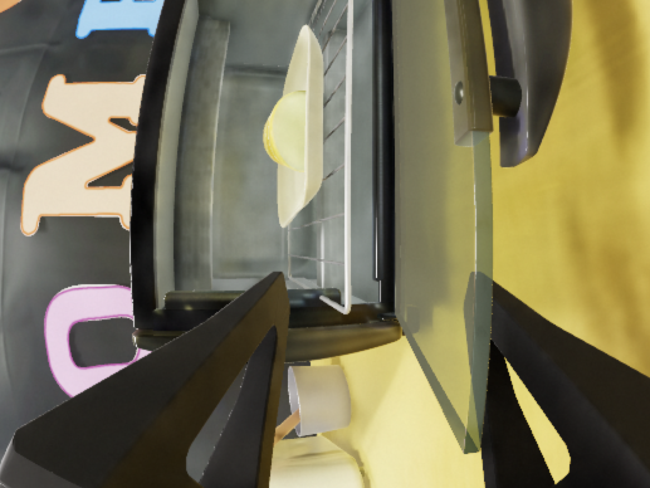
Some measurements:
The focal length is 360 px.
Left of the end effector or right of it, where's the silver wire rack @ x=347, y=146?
Left.
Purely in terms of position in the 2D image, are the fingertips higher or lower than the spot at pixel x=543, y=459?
Higher.
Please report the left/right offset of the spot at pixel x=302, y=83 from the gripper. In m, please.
0.062 m to the left.
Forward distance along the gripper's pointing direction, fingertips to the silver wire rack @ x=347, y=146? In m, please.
0.101 m.
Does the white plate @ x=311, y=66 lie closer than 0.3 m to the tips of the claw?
Yes.
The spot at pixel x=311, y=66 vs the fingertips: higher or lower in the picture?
Higher.
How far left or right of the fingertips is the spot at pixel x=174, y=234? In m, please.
0.173 m to the left.
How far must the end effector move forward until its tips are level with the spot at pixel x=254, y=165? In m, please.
0.326 m.
